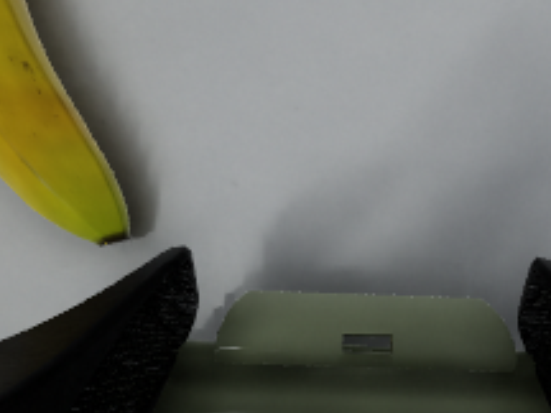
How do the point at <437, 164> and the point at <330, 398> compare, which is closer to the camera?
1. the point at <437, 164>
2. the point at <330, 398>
2.
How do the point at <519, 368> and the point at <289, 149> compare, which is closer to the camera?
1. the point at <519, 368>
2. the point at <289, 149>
1.
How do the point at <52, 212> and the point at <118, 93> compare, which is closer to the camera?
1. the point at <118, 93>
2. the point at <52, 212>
2.
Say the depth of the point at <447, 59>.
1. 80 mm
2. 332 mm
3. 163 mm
3.
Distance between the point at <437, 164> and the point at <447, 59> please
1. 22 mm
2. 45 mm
2.
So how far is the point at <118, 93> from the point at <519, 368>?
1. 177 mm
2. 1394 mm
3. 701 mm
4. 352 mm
1.
